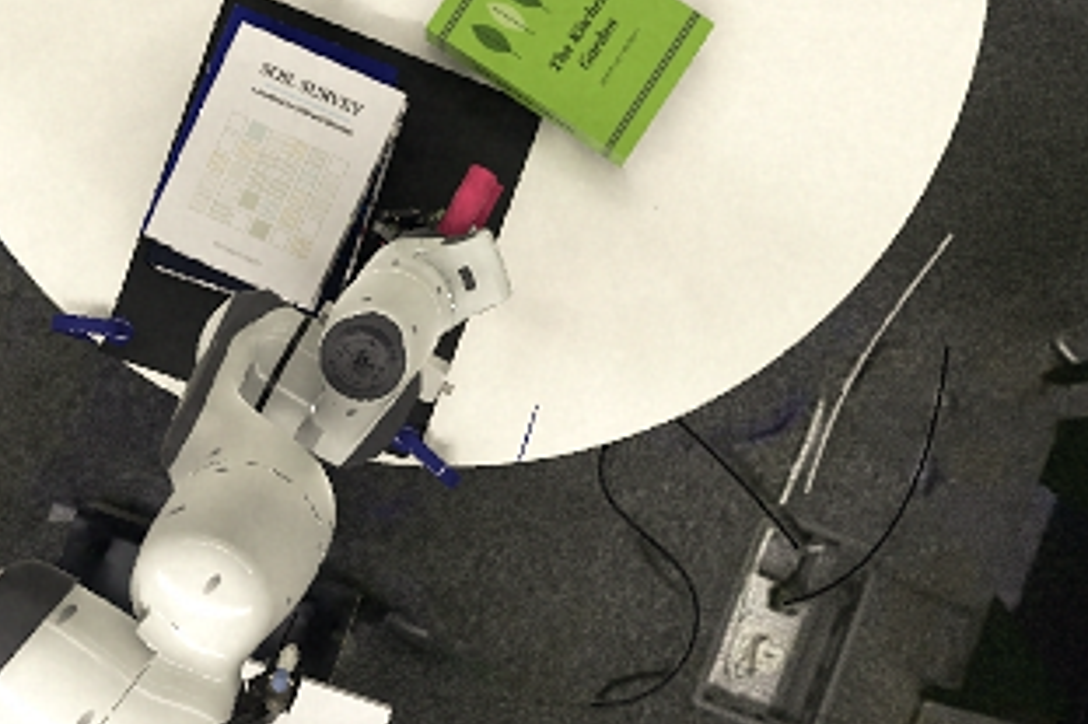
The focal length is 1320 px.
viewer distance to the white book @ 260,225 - 1.31 m
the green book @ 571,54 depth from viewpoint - 1.39 m
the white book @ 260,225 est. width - 0.18 m
